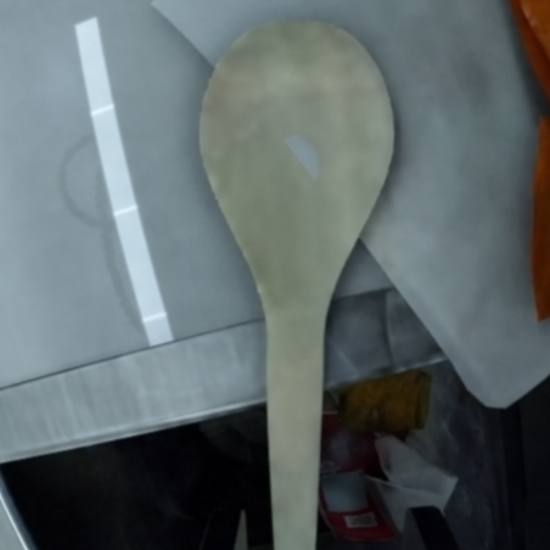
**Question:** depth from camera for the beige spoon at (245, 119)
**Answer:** 92 millimeters

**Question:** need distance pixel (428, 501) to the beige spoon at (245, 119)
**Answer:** 299 millimeters

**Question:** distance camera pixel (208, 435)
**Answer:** 403 millimeters

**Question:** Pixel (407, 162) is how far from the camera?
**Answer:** 94 millimeters

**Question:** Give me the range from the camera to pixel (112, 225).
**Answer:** 99 millimeters

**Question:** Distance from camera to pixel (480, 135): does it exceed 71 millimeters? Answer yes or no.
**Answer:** yes

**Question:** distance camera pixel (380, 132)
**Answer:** 89 millimeters

